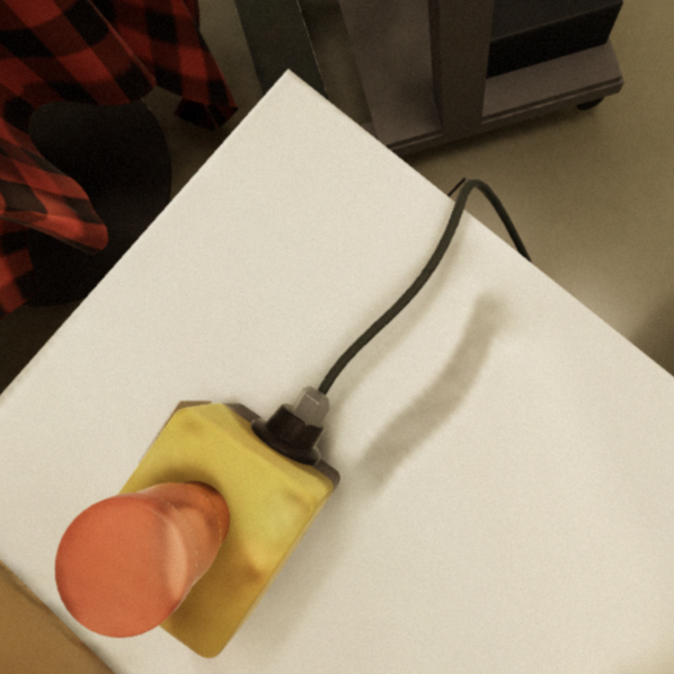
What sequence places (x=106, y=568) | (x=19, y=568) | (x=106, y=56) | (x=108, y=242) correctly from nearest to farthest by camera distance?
(x=106, y=568) → (x=19, y=568) → (x=106, y=56) → (x=108, y=242)

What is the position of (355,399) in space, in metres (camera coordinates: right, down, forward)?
(0.014, 0.035, 0.231)

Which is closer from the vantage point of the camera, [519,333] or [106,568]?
[106,568]

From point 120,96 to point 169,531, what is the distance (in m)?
0.741

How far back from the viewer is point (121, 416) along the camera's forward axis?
10.23 inches

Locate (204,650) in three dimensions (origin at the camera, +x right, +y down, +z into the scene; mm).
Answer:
(-47, 120, 170)

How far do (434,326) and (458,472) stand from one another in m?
0.077

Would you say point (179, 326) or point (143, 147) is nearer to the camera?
point (179, 326)

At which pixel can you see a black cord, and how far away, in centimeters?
(481,186), 22.7 centimeters

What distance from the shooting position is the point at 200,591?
173mm

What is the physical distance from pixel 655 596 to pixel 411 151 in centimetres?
93.1

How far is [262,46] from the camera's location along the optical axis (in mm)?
1066

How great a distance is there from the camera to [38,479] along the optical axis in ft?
0.868

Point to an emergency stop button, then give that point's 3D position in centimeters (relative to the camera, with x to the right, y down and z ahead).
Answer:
(177,558), at (-4.3, 6.5, 13.5)

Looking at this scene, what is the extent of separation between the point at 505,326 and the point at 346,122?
0.140 m

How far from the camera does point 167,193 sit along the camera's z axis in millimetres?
1151

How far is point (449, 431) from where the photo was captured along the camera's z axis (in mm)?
217

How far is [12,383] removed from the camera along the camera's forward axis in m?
0.277

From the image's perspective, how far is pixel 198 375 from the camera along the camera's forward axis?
25.3 centimetres
